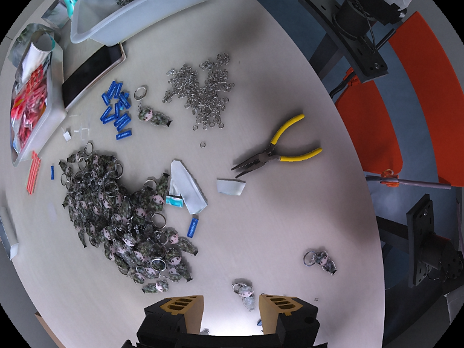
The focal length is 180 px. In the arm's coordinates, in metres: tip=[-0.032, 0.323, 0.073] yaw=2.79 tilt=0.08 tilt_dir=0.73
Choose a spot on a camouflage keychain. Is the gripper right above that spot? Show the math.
Camouflage keychain: at (247, 301)
Going straight down, the gripper lands at: (234, 253)
Error right in the image ≈ 0.020 m
Error up in the image ≈ -0.090 m
Image right, in the arm's axes = (cos(yaw), sin(yaw)) = (cos(2.79), sin(2.79)) = (-0.939, 0.344)
Image up, in the arm's axes = (-sin(yaw), cos(yaw)) = (-0.344, -0.939)
Move = error right · image right + error up · image up = 0.020 · (-0.939, 0.344) + (-0.090) · (-0.344, -0.939) = (0.012, 0.091) m
Target = tip + move = (-0.032, 0.323) + (0.012, 0.091) = (-0.020, 0.414) m
Length of the move = √(0.012² + 0.091²) = 0.092 m
Lined up (within 0.02 m)? 0.092 ≥ 0.02, so no
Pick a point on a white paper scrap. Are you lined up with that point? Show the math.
White paper scrap: at (234, 185)
Going straight down, the gripper lands at: (234, 253)
Error right in the image ≈ 0.000 m
Error up in the image ≈ 0.099 m
Image right, in the arm's axes = (cos(yaw), sin(yaw)) = (cos(2.79), sin(2.79)) = (-0.939, 0.344)
Image up, in the arm's axes = (-sin(yaw), cos(yaw)) = (-0.344, -0.939)
Move = error right · image right + error up · image up = 0.000 · (-0.939, 0.344) + 0.099 · (-0.344, -0.939) = (-0.034, -0.093) m
Target = tip + move = (-0.032, 0.323) + (-0.034, -0.093) = (-0.066, 0.230) m
Length of the move = √((-0.034)² + (-0.093)²) = 0.099 m
Lined up (within 0.02 m)? 0.099 ≥ 0.02, so no
